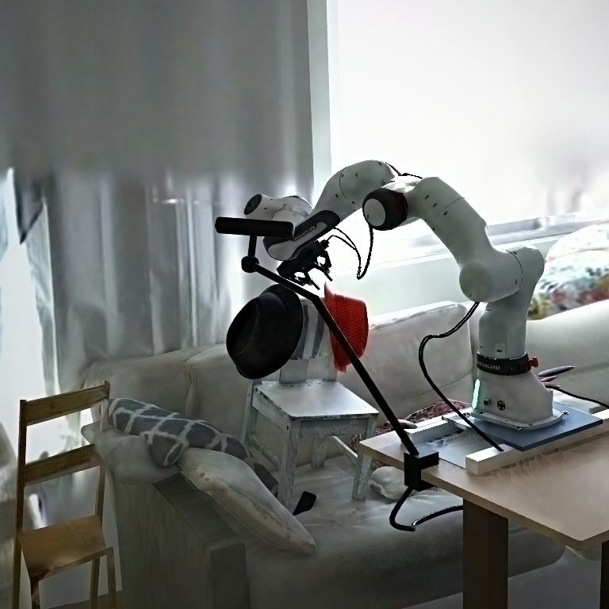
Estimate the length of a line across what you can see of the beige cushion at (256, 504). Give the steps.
Physical size ≈ 41.6 cm
Endpoints: (187, 448), (313, 550)
Size in pixels = √((313 − 187)² + (550 − 448)²) = 162 px
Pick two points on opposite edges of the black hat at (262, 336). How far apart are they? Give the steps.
Physical size ≈ 25.4 cm
Endpoints: (235, 364), (300, 299)
Size in pixels = √((300 − 235)² + (364 − 299)²) = 92 px
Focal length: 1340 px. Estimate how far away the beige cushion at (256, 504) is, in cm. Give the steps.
Distance = focal length × physical size ÷ size in pixels = 1340 × 41.6 ÷ 162 = 344.1 cm
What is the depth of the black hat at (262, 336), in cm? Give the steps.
Distance = focal length × physical size ÷ size in pixels = 1340 × 25.4 ÷ 92 = 370.0 cm
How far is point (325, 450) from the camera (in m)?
3.882
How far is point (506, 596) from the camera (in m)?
2.966
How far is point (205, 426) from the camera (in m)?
3.485
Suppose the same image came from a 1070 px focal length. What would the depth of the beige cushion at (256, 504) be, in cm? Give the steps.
Distance = focal length × physical size ÷ size in pixels = 1070 × 41.6 ÷ 162 = 274.8 cm
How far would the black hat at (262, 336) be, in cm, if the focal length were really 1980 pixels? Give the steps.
Distance = focal length × physical size ÷ size in pixels = 1980 × 25.4 ÷ 92 = 546.7 cm
